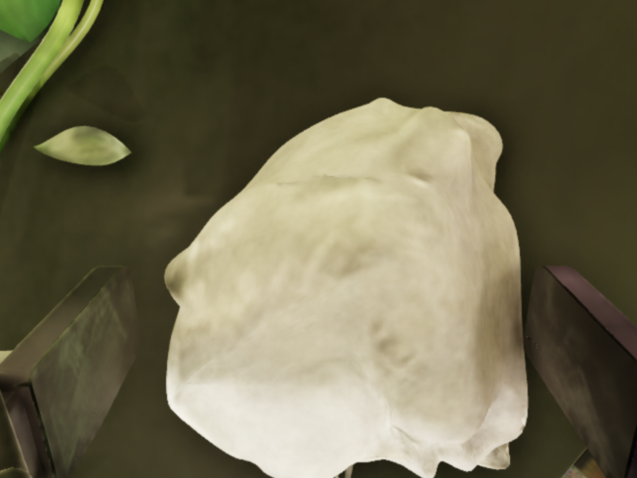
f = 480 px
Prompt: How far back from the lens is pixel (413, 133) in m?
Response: approx. 0.092 m

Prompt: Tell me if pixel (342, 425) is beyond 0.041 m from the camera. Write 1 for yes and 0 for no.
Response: 1

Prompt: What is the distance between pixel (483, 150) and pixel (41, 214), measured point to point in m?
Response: approx. 0.146 m

